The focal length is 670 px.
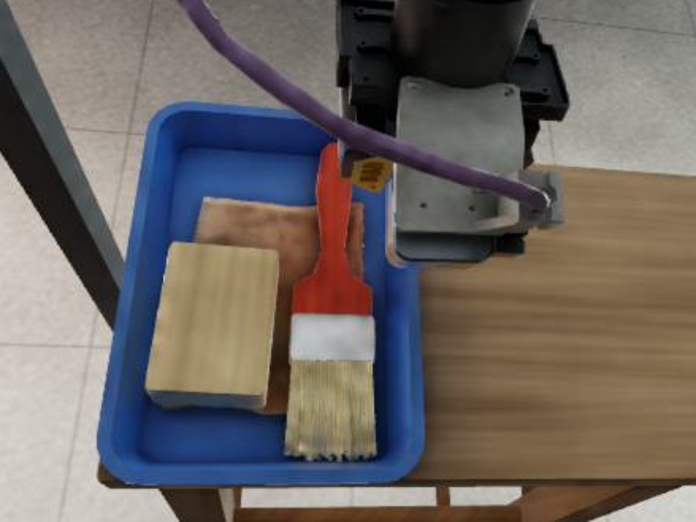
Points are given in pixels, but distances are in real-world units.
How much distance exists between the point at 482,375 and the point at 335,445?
0.354 ft

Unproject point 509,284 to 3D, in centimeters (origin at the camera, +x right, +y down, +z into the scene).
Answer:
(11.0, 1.6, 44.9)

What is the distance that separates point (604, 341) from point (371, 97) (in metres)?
0.252

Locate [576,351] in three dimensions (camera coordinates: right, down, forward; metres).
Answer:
(0.150, 0.060, 0.432)

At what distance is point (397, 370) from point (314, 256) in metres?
0.093

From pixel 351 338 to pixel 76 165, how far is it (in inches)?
17.18

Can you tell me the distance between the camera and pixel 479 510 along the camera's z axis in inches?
28.80

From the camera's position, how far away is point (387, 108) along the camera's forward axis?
0.296 m

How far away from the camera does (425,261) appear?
0.267 m

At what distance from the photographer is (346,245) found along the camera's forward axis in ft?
1.443

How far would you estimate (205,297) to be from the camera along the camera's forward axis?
381 millimetres

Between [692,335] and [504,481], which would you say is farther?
[692,335]

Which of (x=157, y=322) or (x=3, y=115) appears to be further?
(x=3, y=115)

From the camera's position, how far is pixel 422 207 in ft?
0.883

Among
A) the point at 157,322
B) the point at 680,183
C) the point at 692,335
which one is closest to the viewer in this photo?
the point at 157,322

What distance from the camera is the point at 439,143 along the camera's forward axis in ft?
0.870

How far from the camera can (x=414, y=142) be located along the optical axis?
26.4 cm

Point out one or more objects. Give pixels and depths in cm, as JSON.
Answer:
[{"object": "wooden sanding block", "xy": [221, 319], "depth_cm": 37.7}, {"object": "brush", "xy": [336, 330], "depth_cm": 39.7}]
